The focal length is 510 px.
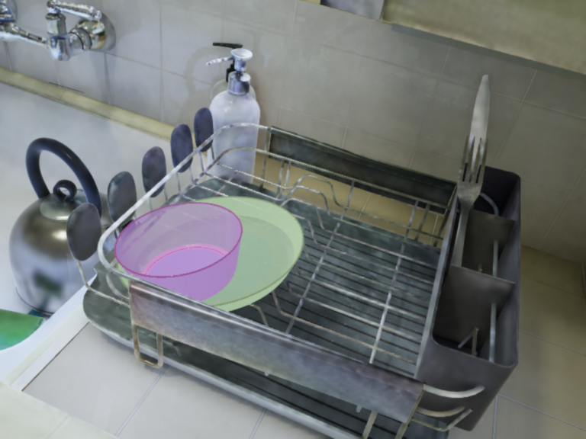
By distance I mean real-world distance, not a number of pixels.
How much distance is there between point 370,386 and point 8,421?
31.0 cm

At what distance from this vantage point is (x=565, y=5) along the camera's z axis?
325 millimetres

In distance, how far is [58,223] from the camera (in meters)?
0.701

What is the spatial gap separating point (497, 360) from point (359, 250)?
0.915ft

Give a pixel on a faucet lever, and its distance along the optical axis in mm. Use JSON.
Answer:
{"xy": [64, 6], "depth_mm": 721}

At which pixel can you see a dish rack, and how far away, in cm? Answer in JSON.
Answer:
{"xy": [307, 350], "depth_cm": 39.4}

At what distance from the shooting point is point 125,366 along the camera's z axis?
0.506 metres

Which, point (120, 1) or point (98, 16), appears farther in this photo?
point (120, 1)

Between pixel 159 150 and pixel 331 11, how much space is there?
1.016ft

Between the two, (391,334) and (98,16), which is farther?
(98,16)

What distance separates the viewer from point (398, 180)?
64.9cm

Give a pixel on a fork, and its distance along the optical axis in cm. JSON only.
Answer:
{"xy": [468, 197], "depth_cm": 53.0}

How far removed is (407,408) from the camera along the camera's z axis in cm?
39.8

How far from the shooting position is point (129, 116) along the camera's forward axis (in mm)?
898

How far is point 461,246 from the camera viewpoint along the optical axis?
52.3 centimetres

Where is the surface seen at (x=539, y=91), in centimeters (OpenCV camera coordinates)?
(31.2, -16.3, 64.2)

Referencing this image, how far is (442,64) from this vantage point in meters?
0.667

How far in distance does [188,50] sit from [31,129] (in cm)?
38.3

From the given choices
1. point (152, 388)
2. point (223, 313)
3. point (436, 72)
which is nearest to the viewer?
point (223, 313)

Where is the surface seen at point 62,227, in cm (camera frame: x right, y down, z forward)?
(-31.7, 1.1, 69.9)
